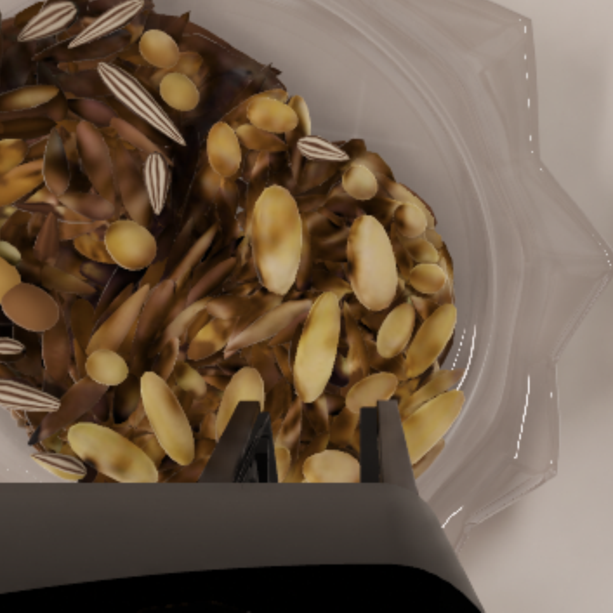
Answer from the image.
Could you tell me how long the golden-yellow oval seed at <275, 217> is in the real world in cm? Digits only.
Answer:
2.6
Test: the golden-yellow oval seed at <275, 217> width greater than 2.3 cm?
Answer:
no
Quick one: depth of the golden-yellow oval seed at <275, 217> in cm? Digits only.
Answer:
14.2
